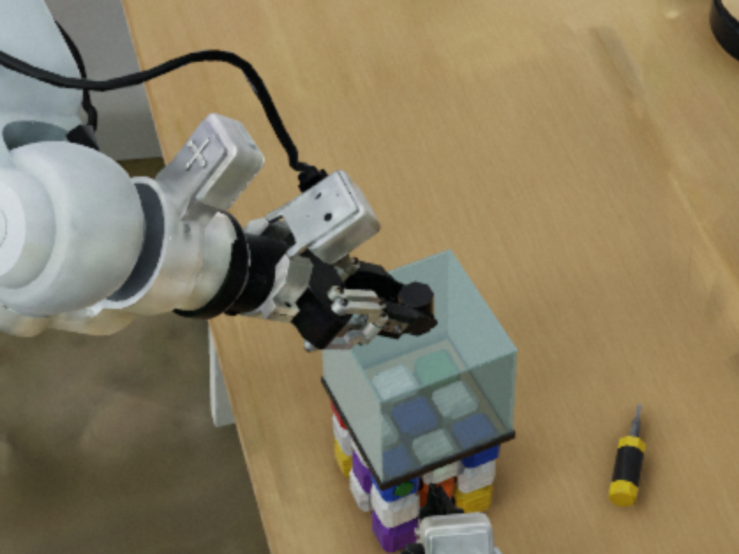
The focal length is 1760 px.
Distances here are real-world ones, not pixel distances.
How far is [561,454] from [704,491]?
109 millimetres

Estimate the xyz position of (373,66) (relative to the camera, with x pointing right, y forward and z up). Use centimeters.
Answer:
(0.3, 163.3, 19.7)

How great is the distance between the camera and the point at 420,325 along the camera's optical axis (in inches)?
45.56

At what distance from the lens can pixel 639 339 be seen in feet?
4.631

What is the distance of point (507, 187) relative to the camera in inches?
60.06

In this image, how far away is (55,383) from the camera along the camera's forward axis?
232.7 cm

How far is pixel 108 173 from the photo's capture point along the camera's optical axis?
3.116ft

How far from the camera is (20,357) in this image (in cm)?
235.8

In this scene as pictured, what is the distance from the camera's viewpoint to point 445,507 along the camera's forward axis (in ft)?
3.694

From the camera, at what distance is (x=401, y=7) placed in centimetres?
168.7

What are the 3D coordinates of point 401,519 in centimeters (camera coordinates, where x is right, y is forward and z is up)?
(2.3, 125.3, -17.1)

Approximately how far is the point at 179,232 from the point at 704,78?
771mm
